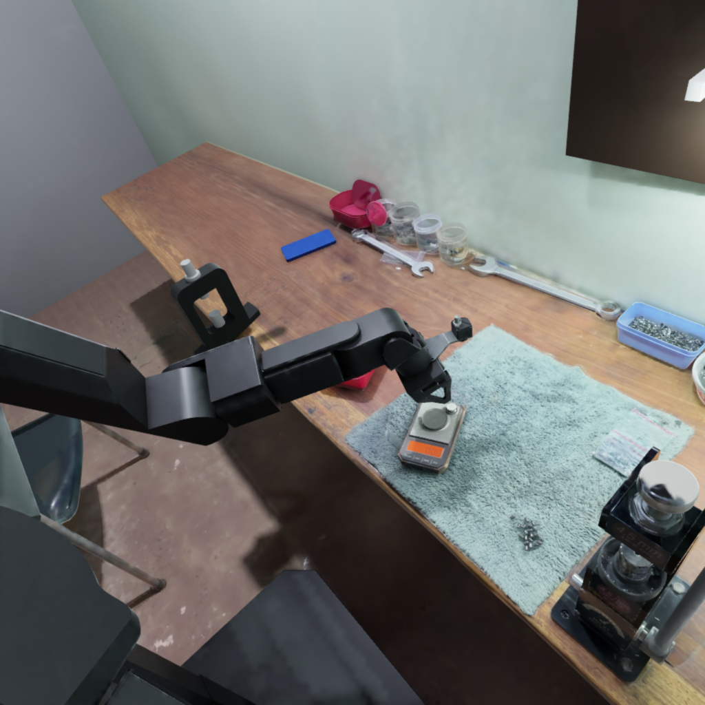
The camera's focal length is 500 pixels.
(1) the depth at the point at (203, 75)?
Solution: ~184.4 cm.
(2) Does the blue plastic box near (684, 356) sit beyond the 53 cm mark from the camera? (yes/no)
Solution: Yes.
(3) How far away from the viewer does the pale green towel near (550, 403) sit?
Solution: ~86.5 cm.
